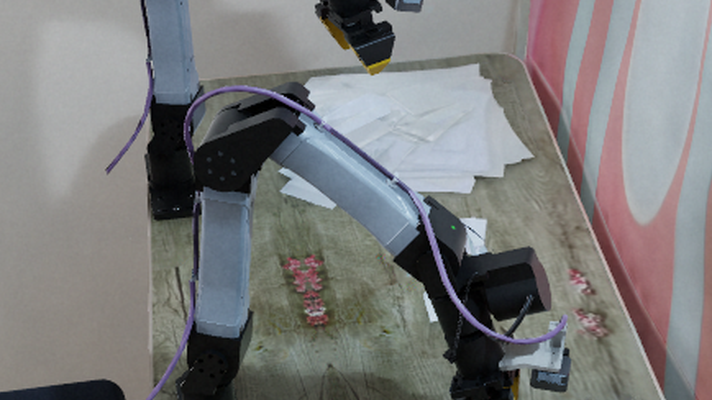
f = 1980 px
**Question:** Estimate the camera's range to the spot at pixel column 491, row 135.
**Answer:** 291 cm

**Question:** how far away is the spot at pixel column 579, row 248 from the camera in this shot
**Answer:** 267 cm

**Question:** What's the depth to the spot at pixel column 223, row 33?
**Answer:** 339 cm

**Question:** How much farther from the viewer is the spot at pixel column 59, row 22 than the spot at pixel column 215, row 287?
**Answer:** 111 cm

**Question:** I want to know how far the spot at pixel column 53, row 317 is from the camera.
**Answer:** 360 cm

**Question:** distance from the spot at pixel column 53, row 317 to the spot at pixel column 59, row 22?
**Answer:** 58 cm

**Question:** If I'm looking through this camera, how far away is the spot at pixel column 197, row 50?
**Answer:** 340 cm

